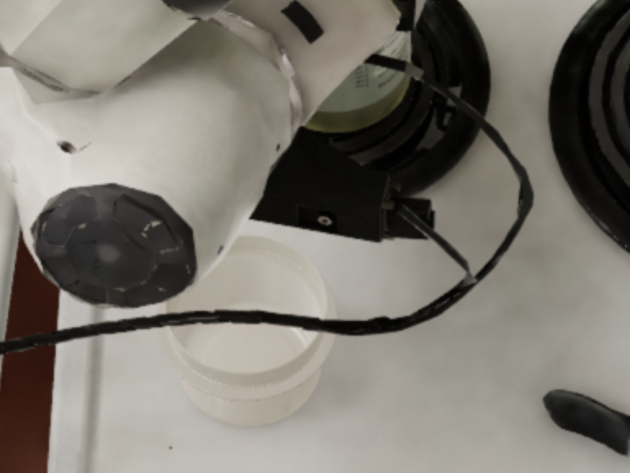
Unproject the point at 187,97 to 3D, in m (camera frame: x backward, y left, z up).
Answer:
(-1.080, 0.054, 0.059)

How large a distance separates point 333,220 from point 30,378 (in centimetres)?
117.0

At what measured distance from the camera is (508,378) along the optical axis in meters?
1.375

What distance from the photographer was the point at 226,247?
1085 millimetres

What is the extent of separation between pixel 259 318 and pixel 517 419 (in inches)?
6.51

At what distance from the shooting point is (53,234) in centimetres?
105.2

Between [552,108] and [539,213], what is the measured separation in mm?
70

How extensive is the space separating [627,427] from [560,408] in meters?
0.040

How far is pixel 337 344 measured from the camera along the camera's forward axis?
4.553ft

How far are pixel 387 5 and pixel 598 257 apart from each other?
12.67 inches

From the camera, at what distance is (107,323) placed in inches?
51.21

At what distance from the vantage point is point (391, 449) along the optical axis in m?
1.353

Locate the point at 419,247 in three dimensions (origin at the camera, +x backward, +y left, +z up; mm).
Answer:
(-1420, -59, -6)

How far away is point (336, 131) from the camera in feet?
4.683

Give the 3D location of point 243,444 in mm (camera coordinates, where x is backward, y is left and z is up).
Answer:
(-1355, 39, -111)

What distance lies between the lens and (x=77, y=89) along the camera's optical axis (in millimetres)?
1070

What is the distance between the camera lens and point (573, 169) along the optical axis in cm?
144.0
